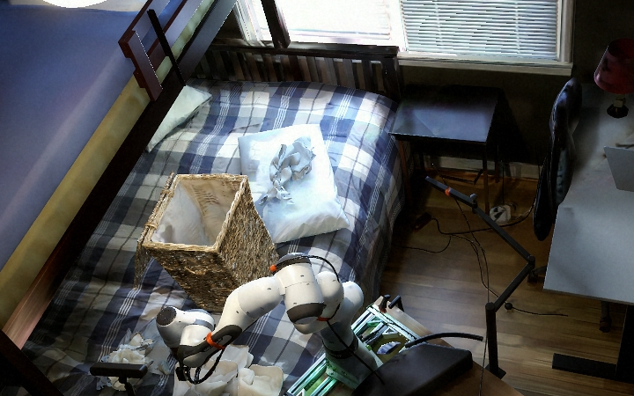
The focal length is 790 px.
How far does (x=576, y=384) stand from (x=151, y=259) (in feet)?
6.48

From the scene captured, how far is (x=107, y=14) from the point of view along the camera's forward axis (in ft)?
9.90

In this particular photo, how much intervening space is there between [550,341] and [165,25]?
88.16 inches

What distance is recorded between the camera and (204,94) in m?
4.13

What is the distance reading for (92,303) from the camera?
11.139 ft

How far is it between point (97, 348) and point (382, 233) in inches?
55.02

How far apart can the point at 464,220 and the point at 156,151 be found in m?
1.66

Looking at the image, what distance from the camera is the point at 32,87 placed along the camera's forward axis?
109.61 inches

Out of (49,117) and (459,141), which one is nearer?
(49,117)

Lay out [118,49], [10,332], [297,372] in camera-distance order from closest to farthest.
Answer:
[10,332]
[118,49]
[297,372]

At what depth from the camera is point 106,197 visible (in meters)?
2.78

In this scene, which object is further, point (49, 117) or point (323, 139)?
point (323, 139)

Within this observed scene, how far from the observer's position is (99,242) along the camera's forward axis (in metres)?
3.62

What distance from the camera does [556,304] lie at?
12.456 ft

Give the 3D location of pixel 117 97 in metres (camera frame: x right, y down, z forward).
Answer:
(-0.724, -0.366, 2.855)

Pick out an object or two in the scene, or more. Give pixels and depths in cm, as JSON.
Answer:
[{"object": "wicker laundry basket", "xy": [240, 251], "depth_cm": 304.1}, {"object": "black cord", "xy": [478, 339], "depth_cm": 286.5}, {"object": "light grey cloth", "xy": [281, 167], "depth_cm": 345.7}]

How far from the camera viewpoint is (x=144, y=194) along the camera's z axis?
377.3 centimetres

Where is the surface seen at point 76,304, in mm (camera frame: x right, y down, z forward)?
(-1043, 463, 3409)
